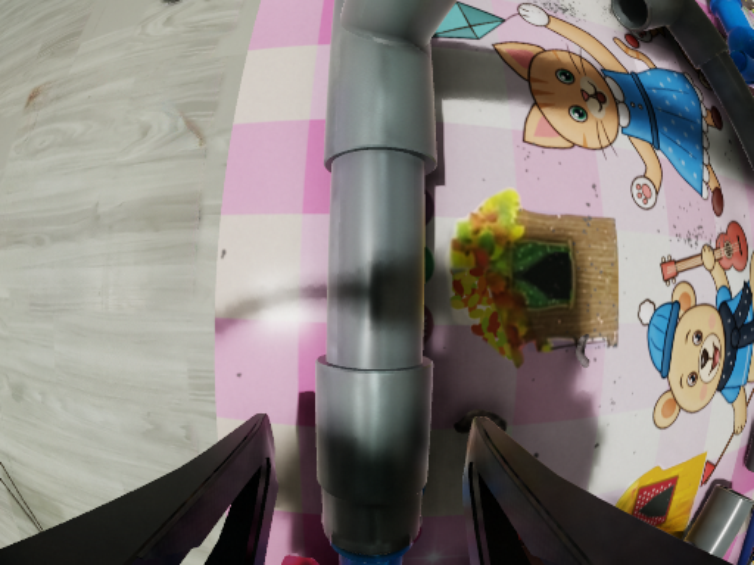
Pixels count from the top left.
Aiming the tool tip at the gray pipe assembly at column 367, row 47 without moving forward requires 0 mm to the left and 100 mm up.
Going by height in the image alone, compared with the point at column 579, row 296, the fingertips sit lower.
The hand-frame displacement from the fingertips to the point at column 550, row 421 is 65 mm to the right, 17 mm down and 20 mm forward.
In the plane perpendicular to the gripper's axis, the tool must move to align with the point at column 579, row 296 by 76 mm to the right and 23 mm up.
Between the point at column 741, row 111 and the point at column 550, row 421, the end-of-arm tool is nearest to the point at column 550, row 421.
